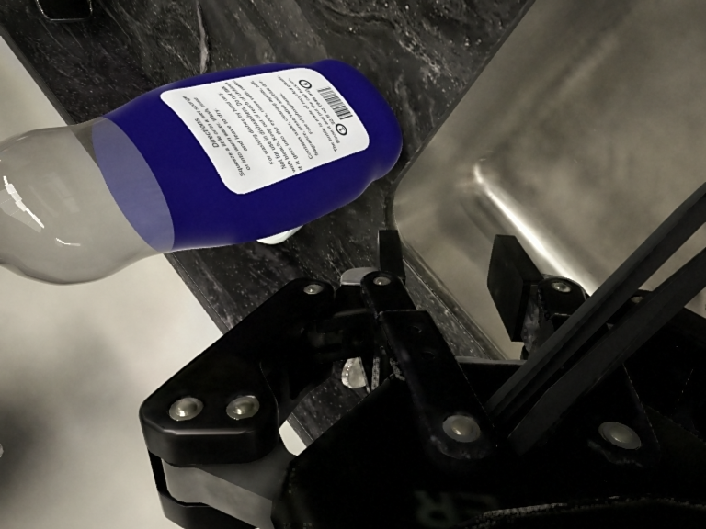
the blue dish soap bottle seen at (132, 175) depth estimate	0.204 m
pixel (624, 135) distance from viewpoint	0.368 m
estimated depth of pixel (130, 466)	0.340 m
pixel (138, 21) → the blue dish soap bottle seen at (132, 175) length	0.391 m
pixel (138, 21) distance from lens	0.498 m
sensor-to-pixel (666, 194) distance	0.366 m
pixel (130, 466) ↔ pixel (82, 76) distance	0.394 m
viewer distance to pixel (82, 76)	0.490 m
